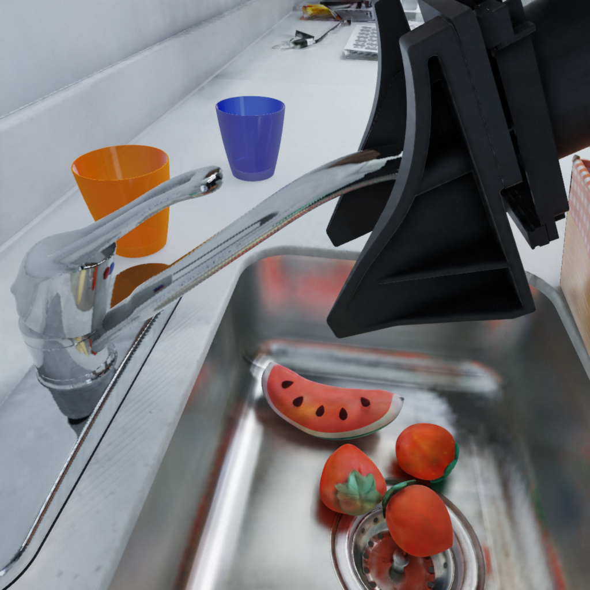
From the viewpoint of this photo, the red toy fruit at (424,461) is 15 inches away.
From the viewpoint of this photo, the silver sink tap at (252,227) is 9 inches away.
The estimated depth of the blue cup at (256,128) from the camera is 19 inches.
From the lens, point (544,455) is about 15 inches away.
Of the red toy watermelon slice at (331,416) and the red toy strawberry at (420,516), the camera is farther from the red toy watermelon slice.
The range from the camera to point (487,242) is 7 inches.
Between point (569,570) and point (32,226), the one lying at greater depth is point (32,226).
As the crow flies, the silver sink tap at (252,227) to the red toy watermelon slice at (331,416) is 10 inches.
